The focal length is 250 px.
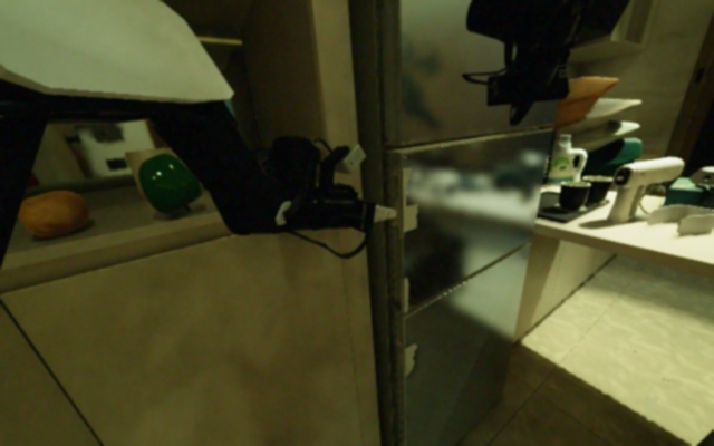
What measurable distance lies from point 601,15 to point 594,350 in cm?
175.4

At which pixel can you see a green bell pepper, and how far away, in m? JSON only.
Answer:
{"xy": [165, 177], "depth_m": 0.361}

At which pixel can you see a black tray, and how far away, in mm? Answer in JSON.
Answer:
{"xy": [542, 209], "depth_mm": 982}

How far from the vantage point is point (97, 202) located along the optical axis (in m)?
0.55

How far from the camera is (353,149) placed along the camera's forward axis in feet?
1.20

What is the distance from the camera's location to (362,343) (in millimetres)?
658

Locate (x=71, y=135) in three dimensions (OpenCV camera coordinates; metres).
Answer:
(-0.751, -0.231, 0.656)

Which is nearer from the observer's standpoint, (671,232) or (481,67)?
(481,67)

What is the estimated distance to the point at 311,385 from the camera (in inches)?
23.57

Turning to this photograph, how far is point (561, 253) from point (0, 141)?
1783 mm

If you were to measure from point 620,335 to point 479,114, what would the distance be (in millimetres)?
1731

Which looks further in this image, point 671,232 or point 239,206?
point 671,232

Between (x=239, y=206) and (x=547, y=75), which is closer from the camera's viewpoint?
(x=239, y=206)

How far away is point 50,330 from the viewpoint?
32.7 centimetres

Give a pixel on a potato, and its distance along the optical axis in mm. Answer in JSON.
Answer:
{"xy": [39, 215], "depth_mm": 314}

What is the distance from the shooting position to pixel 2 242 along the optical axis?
104mm

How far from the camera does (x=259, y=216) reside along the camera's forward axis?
0.793 ft

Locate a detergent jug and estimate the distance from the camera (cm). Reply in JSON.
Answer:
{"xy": [562, 164], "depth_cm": 124.7}

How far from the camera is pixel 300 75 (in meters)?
0.49

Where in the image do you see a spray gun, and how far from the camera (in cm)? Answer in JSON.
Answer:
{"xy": [628, 180], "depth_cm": 77.7}

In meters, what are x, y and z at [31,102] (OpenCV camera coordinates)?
(-0.132, -0.049, 0.101)

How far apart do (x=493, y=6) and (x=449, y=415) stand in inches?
43.58

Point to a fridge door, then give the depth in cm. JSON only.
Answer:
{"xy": [480, 191], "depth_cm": 61.5}
